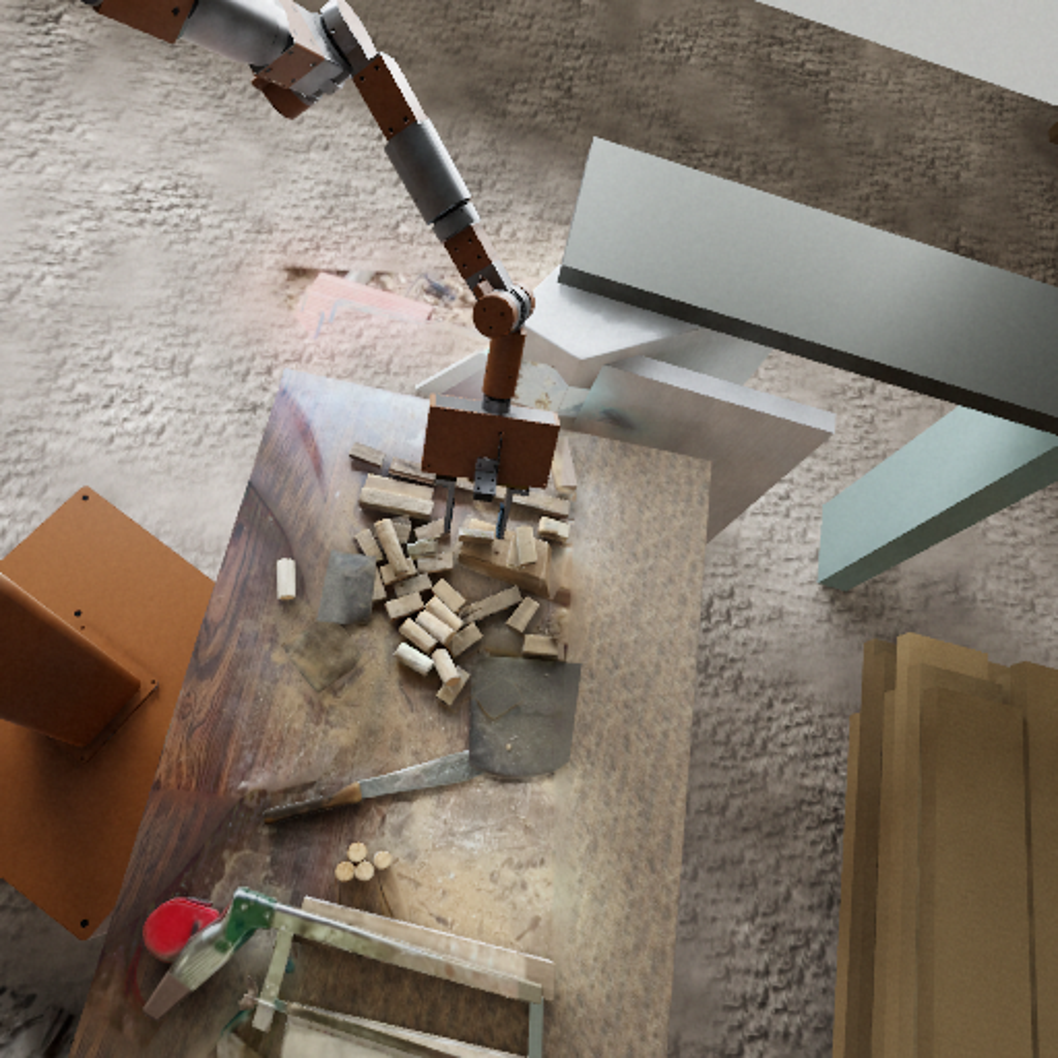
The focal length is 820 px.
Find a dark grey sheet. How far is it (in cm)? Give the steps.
Position in the image: (509, 724)
Edge pixels: (516, 776), (527, 659)
Size in the image = √((527 - 516)² + (776 - 659)²) = 118 px
Physical size ≈ 15.0 cm
Distance from the camera = focal length × physical size / size in the image = 820 × 15.0 / 118 = 104.2 cm
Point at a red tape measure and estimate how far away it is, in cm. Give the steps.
Position in the image: (168, 916)
Edge pixels: (159, 905), (190, 936)
Size in the image = √((190 - 159)² + (936 - 905)²) = 44 px
Physical size ≈ 4.7 cm
Distance from the camera = focal length × physical size / size in the image = 820 × 4.7 / 44 = 87.6 cm
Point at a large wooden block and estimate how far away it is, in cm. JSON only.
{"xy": [496, 556], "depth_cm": 111.4}
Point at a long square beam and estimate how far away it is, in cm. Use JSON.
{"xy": [511, 966], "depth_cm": 92.1}
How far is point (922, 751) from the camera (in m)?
1.642
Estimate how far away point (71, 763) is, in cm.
136.7
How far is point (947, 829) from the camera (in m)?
1.548
